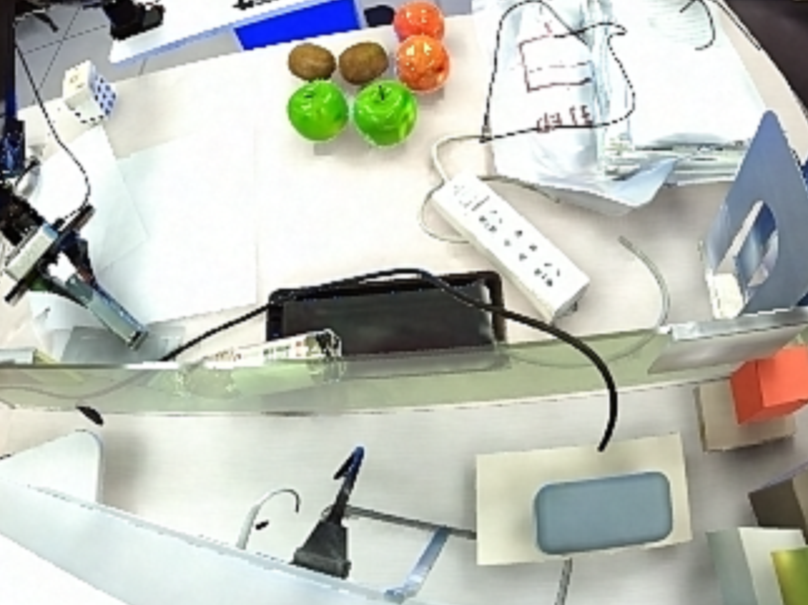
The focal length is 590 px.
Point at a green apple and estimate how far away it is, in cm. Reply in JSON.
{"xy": [317, 116], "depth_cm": 72.9}
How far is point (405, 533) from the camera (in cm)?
52.2
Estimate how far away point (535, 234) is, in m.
0.607
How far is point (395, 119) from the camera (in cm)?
70.0
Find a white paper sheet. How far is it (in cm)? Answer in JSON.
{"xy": [179, 254], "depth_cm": 75.1}
